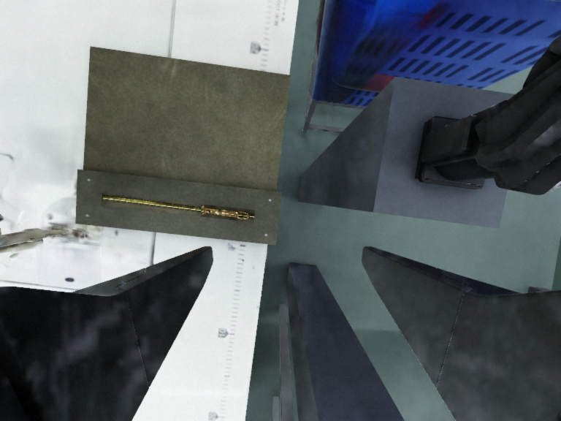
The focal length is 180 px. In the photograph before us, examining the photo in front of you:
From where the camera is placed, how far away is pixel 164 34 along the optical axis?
173 mm

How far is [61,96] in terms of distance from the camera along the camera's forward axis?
0.175 metres

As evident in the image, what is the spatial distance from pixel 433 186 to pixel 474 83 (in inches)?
16.11

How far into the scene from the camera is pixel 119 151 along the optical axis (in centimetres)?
17.8

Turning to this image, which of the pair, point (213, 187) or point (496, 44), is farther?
point (496, 44)

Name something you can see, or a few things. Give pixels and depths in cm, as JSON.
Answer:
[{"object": "olive fabric panel", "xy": [218, 113], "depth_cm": 17.6}, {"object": "olive slotted strip", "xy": [122, 183], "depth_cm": 17.7}, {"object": "white sewing machine plate", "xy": [51, 262], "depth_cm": 18.6}, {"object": "bin stand", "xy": [308, 117], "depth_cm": 67.9}]

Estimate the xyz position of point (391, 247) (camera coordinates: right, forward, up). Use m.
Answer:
(0.582, 0.922, -0.193)

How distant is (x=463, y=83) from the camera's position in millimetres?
388

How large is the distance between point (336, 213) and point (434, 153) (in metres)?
0.773

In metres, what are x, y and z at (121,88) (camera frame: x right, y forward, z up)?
(-0.156, 0.174, 0.120)

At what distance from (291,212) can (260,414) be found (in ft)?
3.770

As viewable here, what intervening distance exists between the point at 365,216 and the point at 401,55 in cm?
70.1

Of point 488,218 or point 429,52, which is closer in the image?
point 488,218

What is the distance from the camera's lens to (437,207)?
19.0 centimetres

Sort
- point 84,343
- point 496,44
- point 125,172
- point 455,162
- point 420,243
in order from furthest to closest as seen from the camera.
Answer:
point 420,243
point 496,44
point 125,172
point 455,162
point 84,343

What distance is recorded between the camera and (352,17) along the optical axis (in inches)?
10.60

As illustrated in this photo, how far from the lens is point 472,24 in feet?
0.818

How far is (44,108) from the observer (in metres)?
0.176
